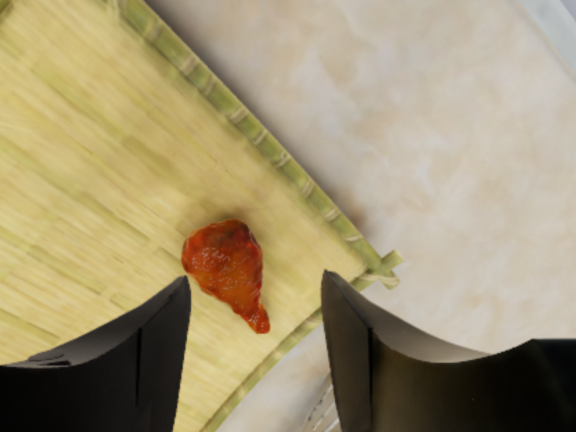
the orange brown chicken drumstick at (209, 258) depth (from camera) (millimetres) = 176
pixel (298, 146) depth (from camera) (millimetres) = 208
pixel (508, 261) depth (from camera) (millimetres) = 286
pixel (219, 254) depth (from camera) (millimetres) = 176
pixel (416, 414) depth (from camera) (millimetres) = 68
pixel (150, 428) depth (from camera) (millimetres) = 100
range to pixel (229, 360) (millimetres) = 223
